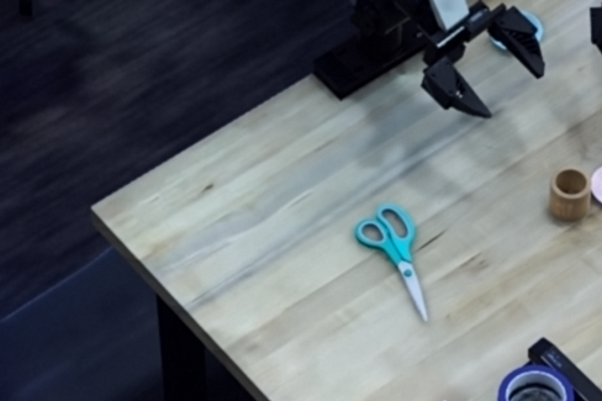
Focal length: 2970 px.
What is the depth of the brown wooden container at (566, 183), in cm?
424.3
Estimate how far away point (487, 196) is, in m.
4.212
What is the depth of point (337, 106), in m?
4.302
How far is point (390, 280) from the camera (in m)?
4.124
